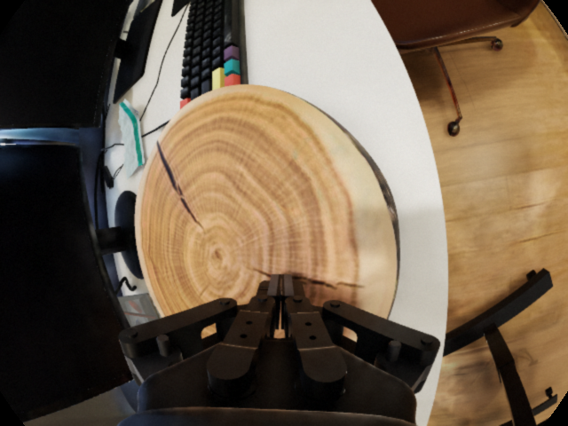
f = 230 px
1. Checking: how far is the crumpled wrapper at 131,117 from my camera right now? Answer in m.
0.374
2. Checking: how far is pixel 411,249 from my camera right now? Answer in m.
0.182
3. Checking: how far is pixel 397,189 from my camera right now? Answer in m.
0.186
